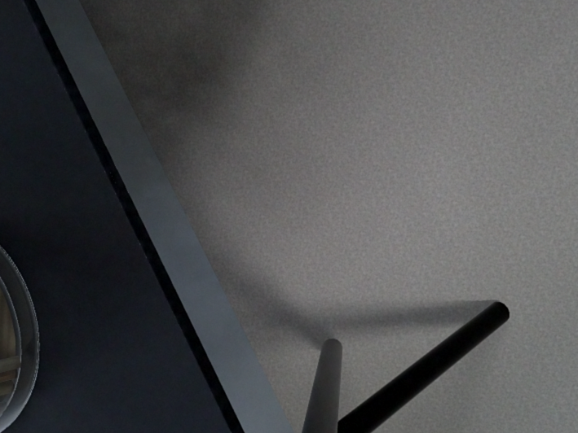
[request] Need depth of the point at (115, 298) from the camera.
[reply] 32.7 cm.
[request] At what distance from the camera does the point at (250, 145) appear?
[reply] 112.4 cm.
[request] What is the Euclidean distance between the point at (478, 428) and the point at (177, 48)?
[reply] 63.7 cm.
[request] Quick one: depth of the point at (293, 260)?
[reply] 112.5 cm.
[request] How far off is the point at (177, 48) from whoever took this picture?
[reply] 114.7 cm.
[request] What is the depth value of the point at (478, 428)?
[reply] 105.5 cm.
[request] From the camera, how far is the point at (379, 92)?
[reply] 103.7 cm.
